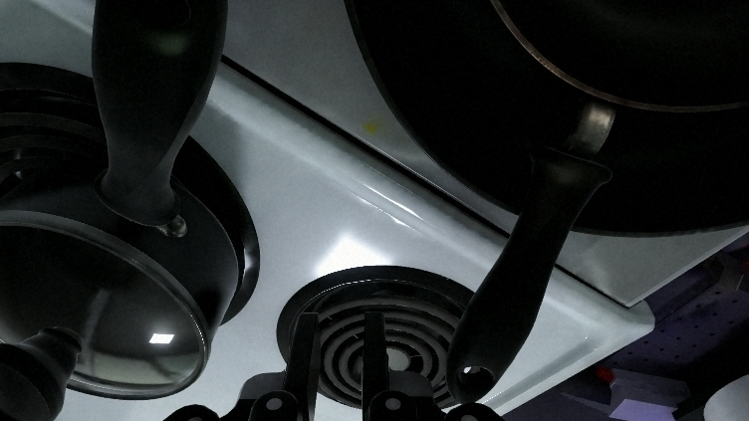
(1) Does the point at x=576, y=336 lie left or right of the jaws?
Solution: right
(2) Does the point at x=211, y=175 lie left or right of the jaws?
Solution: left
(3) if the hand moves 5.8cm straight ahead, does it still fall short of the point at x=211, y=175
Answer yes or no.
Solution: yes
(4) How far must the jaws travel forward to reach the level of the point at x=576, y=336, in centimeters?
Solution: 14.4cm
